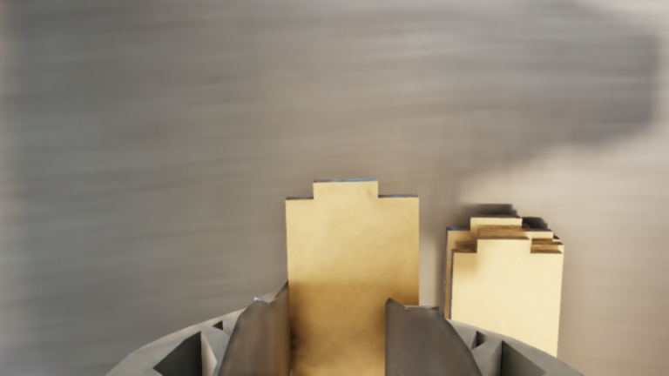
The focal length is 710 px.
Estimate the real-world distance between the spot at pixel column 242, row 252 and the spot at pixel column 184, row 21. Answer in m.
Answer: 0.050
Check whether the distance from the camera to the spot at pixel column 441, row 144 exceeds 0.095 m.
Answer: yep
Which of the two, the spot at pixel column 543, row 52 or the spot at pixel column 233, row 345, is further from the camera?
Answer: spot at pixel column 543, row 52
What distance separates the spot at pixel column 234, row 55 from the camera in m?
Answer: 0.146
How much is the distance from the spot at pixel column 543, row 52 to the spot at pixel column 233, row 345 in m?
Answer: 0.101
